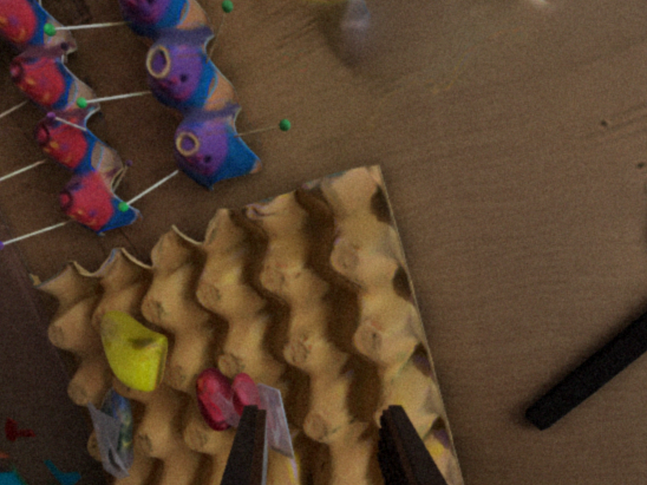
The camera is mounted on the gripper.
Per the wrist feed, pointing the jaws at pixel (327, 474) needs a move down.
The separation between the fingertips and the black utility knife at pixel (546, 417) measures 196 millimeters.
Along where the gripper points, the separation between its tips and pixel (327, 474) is 128 millimeters.
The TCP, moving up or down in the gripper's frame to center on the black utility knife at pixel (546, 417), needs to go 66 millimeters down.
